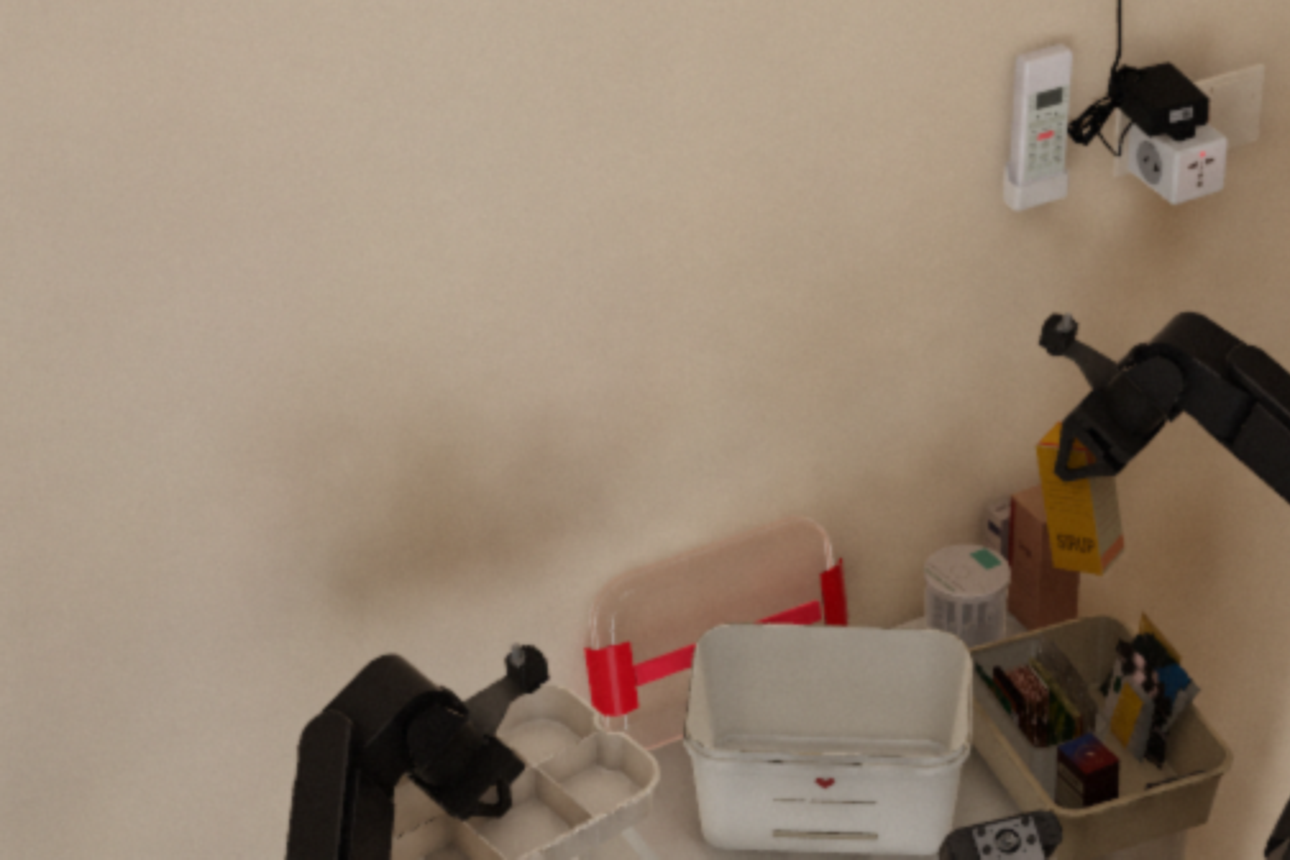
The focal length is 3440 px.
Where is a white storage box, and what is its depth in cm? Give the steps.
Pixel: (753, 740)
Edge pixels: (683, 734), (969, 743)
Apparent size = sqrt((969 - 683)**2 + (743 - 734)**2) = 286 px
Real size ~ 25.0 cm
Distance = focal length * real size / apparent size = 3440 * 25.0 / 286 = 300.7 cm
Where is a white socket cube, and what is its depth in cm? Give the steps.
Pixel: (1186, 175)
Edge pixels: (1129, 165), (1225, 162)
Apparent size = sqrt((1225 - 1129)**2 + (165 - 162)**2) = 96 px
Real size ~ 9.1 cm
Distance = focal length * real size / apparent size = 3440 * 9.1 / 96 = 326.1 cm
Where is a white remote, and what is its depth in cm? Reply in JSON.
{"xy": [1048, 149], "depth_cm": 306.7}
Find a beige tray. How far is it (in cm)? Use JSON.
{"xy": [1142, 817], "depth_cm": 301.1}
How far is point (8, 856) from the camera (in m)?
2.84
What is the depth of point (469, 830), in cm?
272.3
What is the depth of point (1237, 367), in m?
2.93
